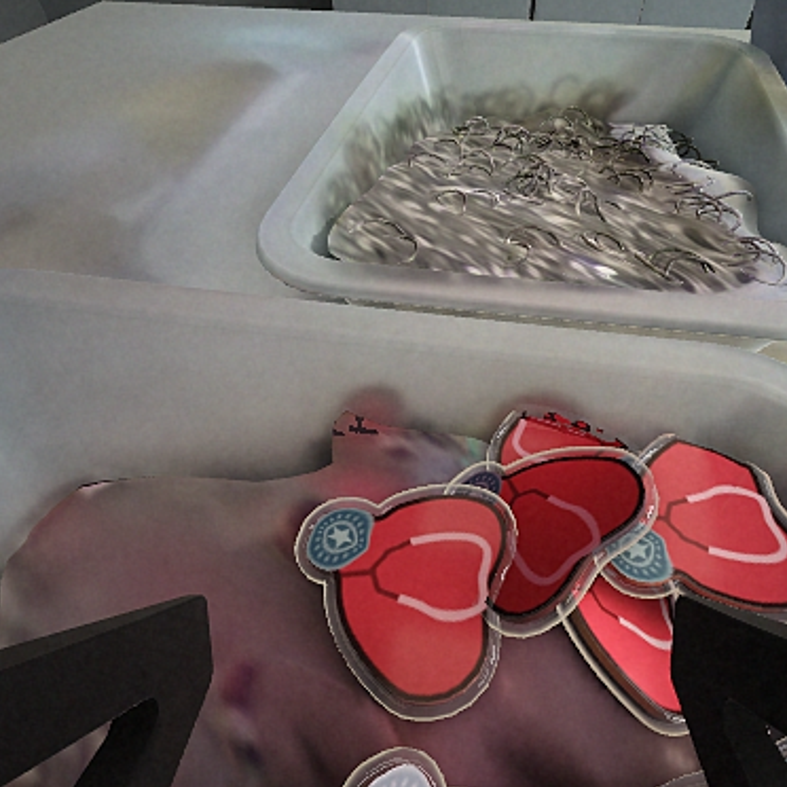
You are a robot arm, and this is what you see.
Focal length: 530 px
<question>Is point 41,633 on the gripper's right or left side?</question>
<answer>Going by the photo, left.</answer>
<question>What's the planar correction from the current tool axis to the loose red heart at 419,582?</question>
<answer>It's 0.6 cm left and 1.8 cm down.</answer>
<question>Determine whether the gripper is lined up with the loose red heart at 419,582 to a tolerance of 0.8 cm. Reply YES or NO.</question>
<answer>NO</answer>
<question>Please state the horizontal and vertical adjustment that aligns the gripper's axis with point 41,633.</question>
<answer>You'd move 12.4 cm left and 5.1 cm down.</answer>
